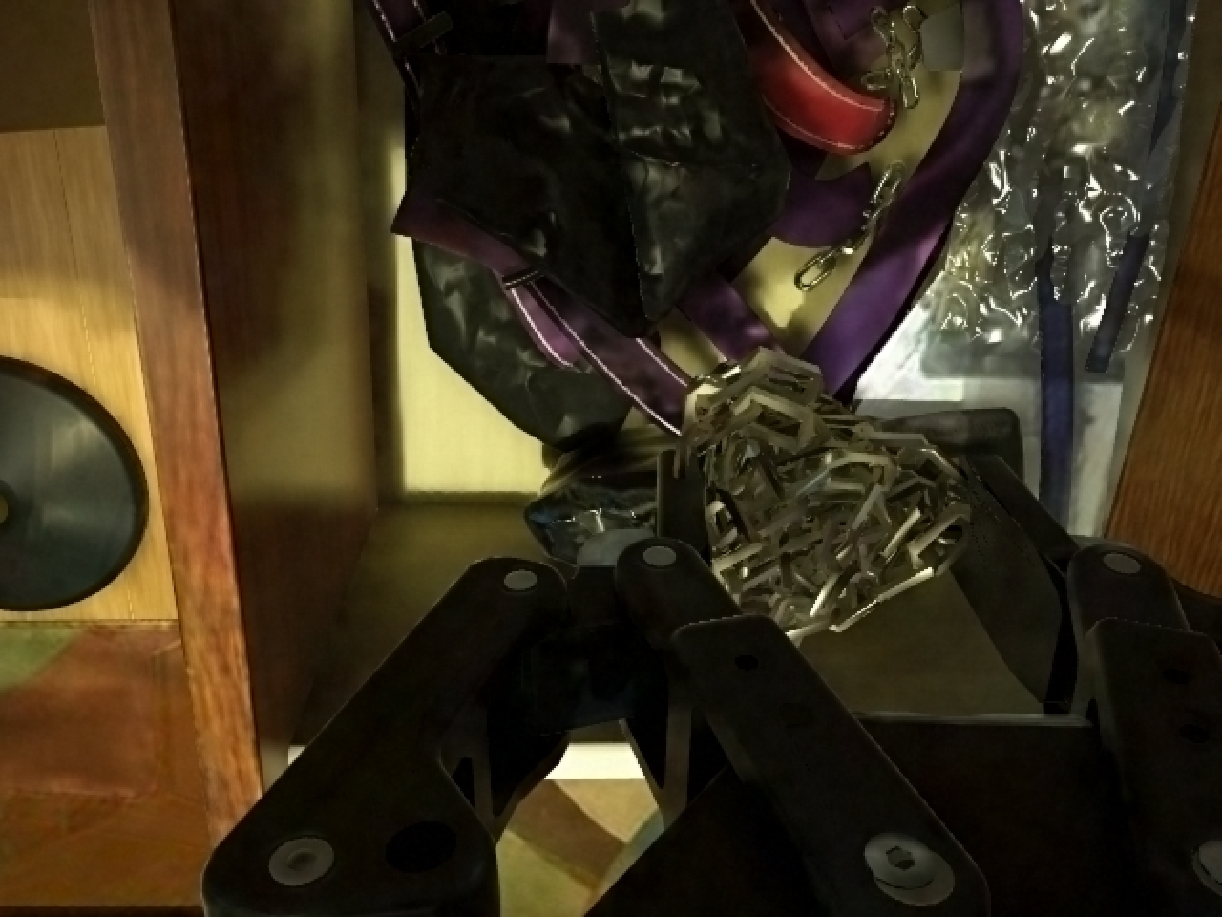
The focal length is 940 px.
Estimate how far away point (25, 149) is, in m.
1.070
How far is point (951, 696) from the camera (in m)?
0.314
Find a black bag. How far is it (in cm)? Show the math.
Pixel: (692, 191)
Edges: (620, 165), (778, 136)
Apparent size = √((778 − 620)² + (165 − 136)²) = 161 px
Real size ≈ 5.4 cm
Depth = focal length × real size / apparent size = 940 × 5.4 / 161 = 31.5 cm
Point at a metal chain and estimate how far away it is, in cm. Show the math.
Pixel: (816, 507)
Edges: (745, 357), (884, 601)
Apparent size = √((884 − 745)² + (601 − 357)²) = 281 px
Real size ≈ 4.8 cm
Depth = focal length × real size / apparent size = 940 × 4.8 / 281 = 16.1 cm
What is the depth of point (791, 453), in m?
0.160
